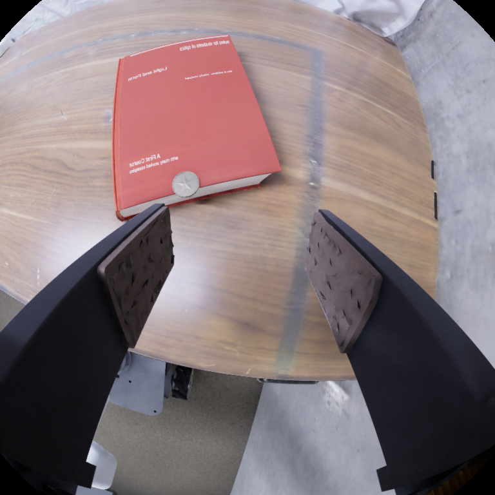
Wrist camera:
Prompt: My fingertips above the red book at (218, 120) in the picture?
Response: No.

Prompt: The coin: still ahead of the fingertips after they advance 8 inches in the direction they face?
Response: no

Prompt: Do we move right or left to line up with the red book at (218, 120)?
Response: The lateral correction needed for the red book is to the left.

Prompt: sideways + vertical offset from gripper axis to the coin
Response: The gripper is lined up with the coin once it moves 2 inches left and 0 inches up.

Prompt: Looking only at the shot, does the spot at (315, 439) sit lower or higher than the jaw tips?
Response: In the shot, the spot at (315, 439) appears lower than the jaw tips.

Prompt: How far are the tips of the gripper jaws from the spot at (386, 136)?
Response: The gap between the jaw tips and the spot at (386, 136) is about 12 inches.

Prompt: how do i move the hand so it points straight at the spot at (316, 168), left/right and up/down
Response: To line the gripper up with the spot at (316, 168), it should move 3 inches right and 0 inches up.

